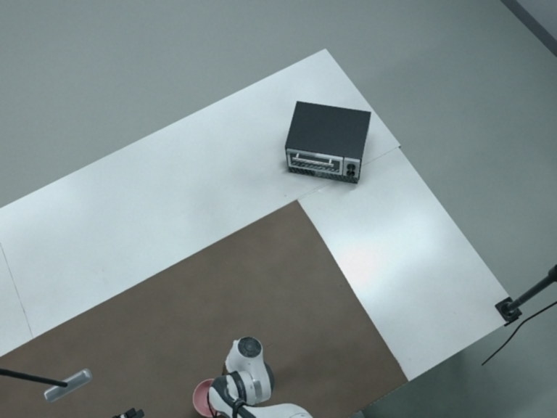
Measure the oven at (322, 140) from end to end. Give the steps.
Actual span: about 29.6 cm
Edges: (287, 135), (365, 148)
Apparent span = sqrt((365 - 287)^2 + (148 - 135)^2) = 79 px
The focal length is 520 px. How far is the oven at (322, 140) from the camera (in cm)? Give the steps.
Depth = focal length * actual span / apparent span = 520 * 29.6 / 79 = 194.8 cm
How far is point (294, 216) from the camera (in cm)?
205.0
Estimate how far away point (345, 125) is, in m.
1.98
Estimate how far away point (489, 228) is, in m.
2.74
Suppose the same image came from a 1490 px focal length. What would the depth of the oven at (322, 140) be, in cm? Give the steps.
Depth = focal length * actual span / apparent span = 1490 * 29.6 / 79 = 558.3 cm
